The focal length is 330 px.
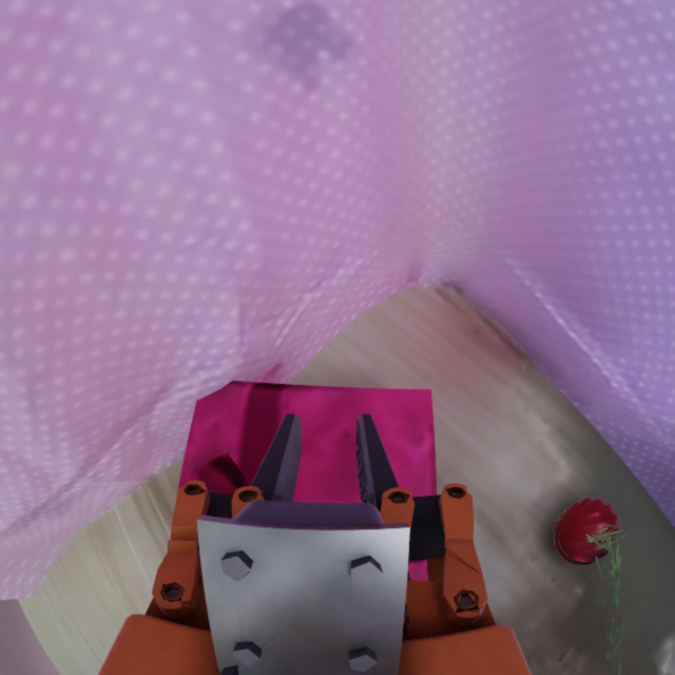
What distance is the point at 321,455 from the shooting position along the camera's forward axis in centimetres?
19.2

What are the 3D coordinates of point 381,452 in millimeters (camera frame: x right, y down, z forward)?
(18, 46, 128)

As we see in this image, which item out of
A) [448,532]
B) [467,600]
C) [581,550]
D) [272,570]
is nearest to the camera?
[272,570]

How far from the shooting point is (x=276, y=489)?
10.5cm

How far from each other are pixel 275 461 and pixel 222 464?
80 mm

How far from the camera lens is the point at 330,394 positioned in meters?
0.213

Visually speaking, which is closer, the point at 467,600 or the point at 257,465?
the point at 467,600

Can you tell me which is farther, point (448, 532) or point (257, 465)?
point (257, 465)

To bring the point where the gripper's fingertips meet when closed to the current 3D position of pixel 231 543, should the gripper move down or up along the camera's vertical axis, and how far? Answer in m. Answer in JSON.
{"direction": "up", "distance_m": 0.023}

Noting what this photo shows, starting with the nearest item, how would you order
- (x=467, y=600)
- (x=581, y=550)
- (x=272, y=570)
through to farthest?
(x=272, y=570), (x=467, y=600), (x=581, y=550)

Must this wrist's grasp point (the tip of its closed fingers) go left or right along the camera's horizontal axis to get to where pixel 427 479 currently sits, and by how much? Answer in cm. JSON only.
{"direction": "right", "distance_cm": 5.8}

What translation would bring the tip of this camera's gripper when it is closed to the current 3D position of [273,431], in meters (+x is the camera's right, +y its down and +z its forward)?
(-0.036, 0.010, 0.037)

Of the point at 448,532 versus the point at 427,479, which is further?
the point at 427,479

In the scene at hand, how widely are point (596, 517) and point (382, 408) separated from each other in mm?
201

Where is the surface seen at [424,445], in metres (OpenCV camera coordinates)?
(0.053, 0.066, 0.190)

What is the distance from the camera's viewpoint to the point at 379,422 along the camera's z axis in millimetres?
201

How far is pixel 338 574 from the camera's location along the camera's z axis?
3.5 centimetres

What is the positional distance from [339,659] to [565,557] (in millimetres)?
279

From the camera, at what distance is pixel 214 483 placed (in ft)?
0.571

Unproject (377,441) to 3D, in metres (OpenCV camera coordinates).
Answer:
(0.017, 0.044, 0.137)

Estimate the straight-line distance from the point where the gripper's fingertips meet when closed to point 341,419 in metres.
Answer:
0.039

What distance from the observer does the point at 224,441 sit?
0.657 feet

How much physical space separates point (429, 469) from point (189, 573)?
15.2 cm

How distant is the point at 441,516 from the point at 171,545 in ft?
0.255

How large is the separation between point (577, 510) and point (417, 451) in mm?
163

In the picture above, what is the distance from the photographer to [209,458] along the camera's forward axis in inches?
7.65

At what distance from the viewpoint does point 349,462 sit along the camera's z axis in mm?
189
